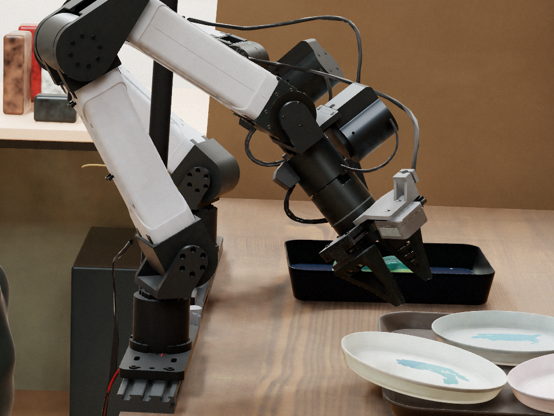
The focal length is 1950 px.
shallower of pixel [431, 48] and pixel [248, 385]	Pixel [248, 385]
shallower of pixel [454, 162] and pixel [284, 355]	Pixel [284, 355]
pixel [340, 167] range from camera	216 centimetres
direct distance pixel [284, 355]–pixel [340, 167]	24 centimetres
